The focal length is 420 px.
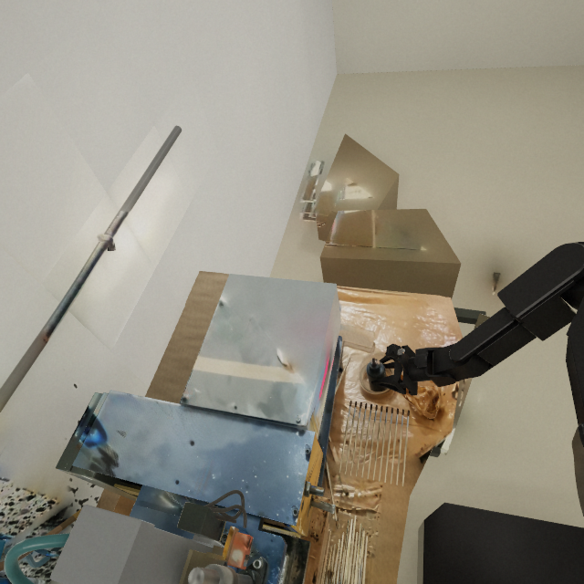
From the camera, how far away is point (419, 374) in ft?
3.062

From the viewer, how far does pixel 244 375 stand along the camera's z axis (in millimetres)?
669

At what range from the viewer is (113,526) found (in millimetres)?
324

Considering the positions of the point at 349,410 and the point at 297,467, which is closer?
the point at 297,467

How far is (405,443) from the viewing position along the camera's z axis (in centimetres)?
98.2

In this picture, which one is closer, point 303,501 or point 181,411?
point 303,501

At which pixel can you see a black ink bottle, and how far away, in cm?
(374, 368), 98.1 cm

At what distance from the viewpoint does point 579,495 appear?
0.608m

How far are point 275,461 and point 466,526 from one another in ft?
3.335

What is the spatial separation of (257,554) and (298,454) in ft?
0.428

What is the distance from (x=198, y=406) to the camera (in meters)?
0.649

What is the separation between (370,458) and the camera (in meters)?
0.975

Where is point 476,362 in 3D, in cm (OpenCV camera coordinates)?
(38.0, 14.5, 85.4)

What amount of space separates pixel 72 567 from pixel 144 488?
301 millimetres

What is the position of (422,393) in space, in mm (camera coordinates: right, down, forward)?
(319, 248, 1013)

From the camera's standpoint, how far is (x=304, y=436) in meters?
0.601

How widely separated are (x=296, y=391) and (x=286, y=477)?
4.89 inches
